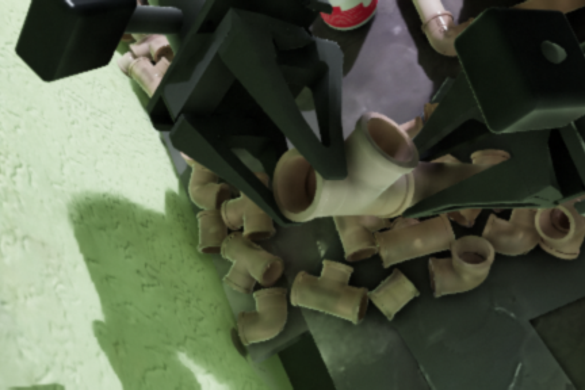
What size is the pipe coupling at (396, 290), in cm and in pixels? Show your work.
Real size: about 3.8 cm
Endpoints: (378, 307), (408, 280)
Size in pixels = sqrt((408 - 378)^2 + (307 - 280)^2) = 40 px
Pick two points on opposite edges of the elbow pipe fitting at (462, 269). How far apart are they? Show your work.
Real size: about 4.9 cm
Endpoints: (457, 239), (466, 291)
Size in pixels = sqrt((466 - 457)^2 + (291 - 239)^2) = 53 px
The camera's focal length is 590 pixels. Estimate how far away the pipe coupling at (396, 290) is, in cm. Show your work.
Depth = focal length * real size / size in pixels = 590 * 3.8 / 40 = 56.0 cm
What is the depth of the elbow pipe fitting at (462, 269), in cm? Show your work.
Depth = focal length * real size / size in pixels = 590 * 4.9 / 53 = 54.5 cm
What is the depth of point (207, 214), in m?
0.662
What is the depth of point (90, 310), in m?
0.419
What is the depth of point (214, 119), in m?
0.308
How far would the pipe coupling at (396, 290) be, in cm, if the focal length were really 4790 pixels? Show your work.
Depth = focal length * real size / size in pixels = 4790 * 3.8 / 40 = 455.1 cm
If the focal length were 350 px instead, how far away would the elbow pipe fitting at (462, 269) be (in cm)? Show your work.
Depth = focal length * real size / size in pixels = 350 * 4.9 / 53 = 32.4 cm
